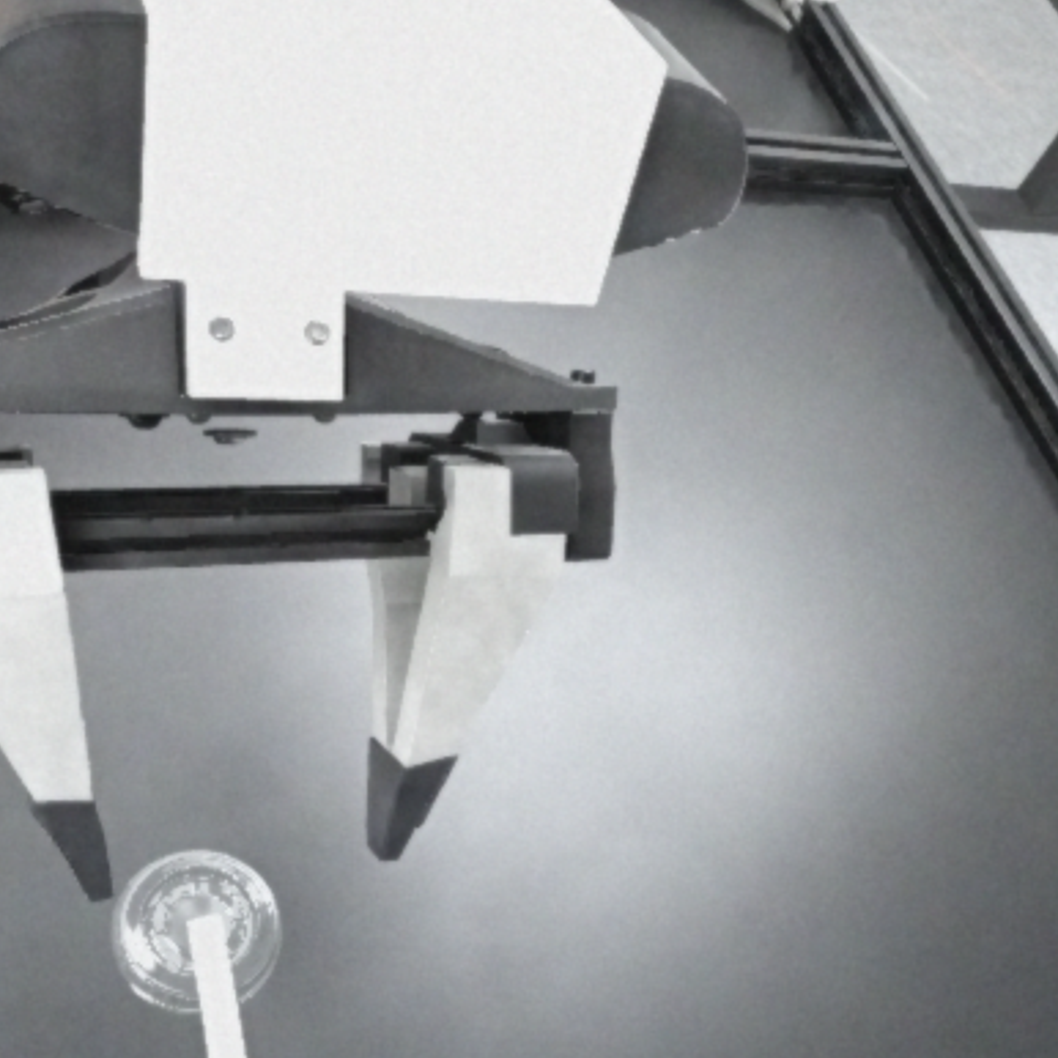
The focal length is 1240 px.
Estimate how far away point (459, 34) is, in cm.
12.8
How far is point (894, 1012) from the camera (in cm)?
39.7
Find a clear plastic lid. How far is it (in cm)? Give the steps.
Pixel: (209, 927)
Edge pixels: (110, 931), (281, 931)
Size in pixels = 281 - 110 = 171 px
Physical size ≈ 4.6 cm
Depth = focal length * physical size / size in pixels = 1240 * 4.6 / 171 = 33.4 cm
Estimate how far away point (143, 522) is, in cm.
22.1
